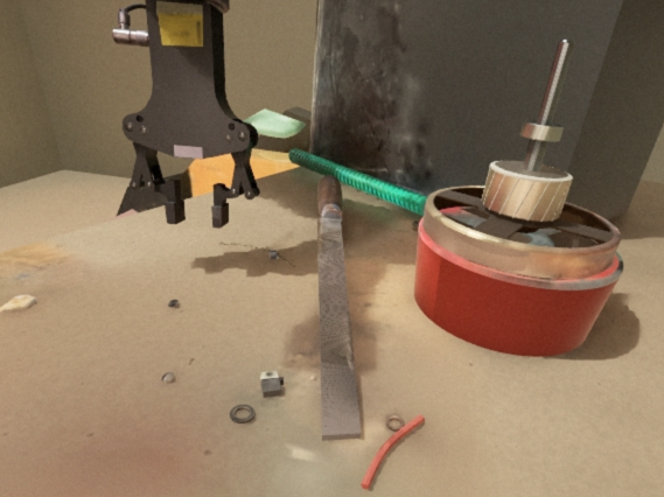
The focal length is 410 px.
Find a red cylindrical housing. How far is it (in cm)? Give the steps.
Position in the image: (542, 307)
Edge pixels: (414, 276), (601, 310)
Span in pixels = √((601 - 414)² + (310 - 276)²) = 190 px
True span ≈ 12.9 cm
Depth = focal length · true span / span in pixels = 410 · 12.9 / 190 = 27.8 cm
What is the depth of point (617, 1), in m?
0.361
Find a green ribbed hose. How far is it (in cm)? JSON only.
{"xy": [412, 200], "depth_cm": 51.3}
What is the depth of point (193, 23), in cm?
26.6
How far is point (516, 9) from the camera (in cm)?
41.8
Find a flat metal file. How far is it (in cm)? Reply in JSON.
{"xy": [335, 340], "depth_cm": 26.5}
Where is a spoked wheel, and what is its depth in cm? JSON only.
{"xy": [531, 187], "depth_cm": 26.9}
